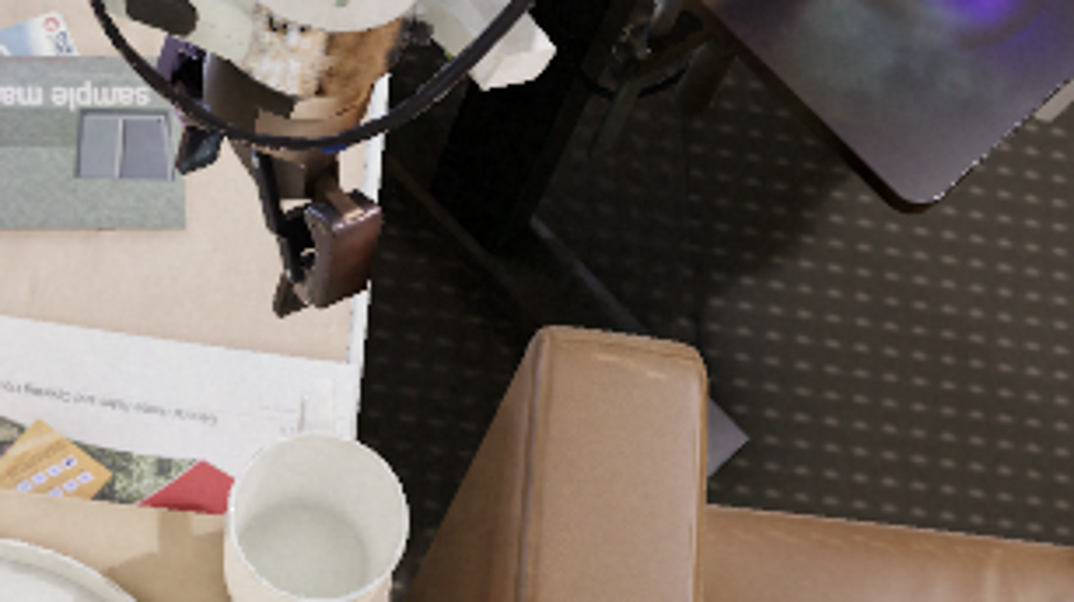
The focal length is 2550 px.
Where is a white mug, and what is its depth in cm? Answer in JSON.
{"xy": [351, 537], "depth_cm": 137.1}
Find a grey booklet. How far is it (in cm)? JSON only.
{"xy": [78, 148], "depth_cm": 146.7}
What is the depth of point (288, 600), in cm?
126.2
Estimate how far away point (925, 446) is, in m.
2.28
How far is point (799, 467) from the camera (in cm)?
225.1
